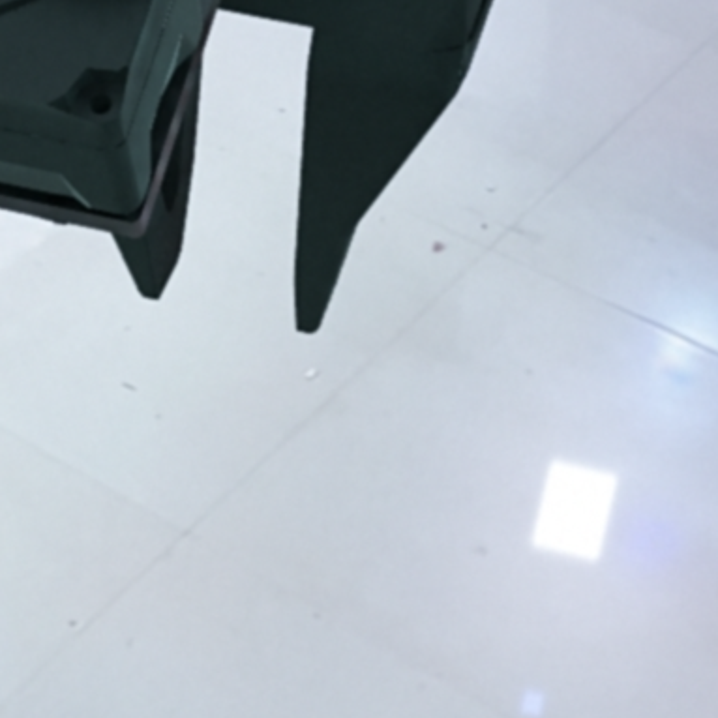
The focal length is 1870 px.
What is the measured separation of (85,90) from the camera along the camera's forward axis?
168mm

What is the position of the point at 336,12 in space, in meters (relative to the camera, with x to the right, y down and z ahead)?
(-0.003, -0.044, 0.238)

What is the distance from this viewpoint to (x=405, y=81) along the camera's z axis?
0.242 m

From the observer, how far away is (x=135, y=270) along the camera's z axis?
0.303 meters

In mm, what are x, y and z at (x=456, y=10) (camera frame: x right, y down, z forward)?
(12, -43, 235)

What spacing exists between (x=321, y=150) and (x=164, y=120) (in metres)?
0.074

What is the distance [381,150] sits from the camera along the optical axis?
0.257 meters

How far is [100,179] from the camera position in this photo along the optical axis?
0.176 m

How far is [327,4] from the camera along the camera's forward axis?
0.782 feet

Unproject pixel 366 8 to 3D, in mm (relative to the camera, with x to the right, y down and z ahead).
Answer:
(1, -44, 238)

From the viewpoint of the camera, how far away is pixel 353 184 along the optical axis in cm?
26.6

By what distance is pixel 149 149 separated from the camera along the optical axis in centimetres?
18.1

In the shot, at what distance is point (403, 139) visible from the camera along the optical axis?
9.96 inches
